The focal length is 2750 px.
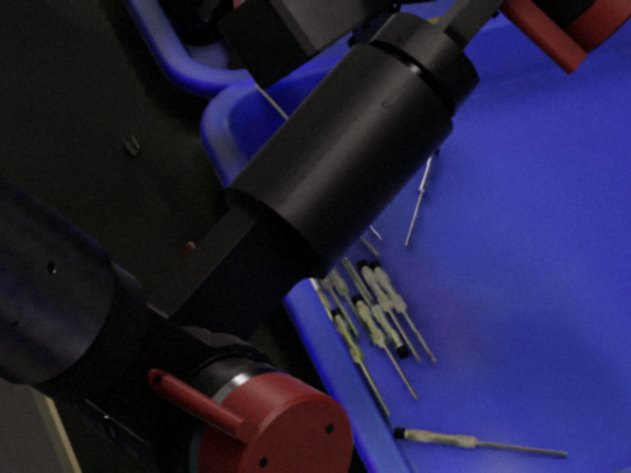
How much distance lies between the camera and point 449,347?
4.815 ft

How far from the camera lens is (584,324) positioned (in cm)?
147.3

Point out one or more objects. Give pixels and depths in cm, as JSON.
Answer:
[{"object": "slender rod", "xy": [334, 277], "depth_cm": 151.2}]

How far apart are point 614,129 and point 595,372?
0.21 metres

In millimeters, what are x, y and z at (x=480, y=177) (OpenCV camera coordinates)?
(94, -34, 1579)

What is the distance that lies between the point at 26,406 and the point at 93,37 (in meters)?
0.94

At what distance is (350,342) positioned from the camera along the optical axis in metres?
1.47

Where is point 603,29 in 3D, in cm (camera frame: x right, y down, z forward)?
(13.1, -9.4, 125.5)

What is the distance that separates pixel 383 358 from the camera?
1465 mm

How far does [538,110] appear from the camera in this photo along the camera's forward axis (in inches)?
63.97

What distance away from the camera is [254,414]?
1.11m

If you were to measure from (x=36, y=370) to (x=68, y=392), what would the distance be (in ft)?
0.09

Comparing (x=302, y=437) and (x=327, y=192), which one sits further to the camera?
(x=327, y=192)

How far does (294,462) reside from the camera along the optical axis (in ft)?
3.69

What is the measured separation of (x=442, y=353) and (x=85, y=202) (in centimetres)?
25.0

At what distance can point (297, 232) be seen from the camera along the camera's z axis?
1.20m

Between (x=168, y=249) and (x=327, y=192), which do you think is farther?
(x=168, y=249)

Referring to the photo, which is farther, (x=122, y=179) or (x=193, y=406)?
(x=122, y=179)
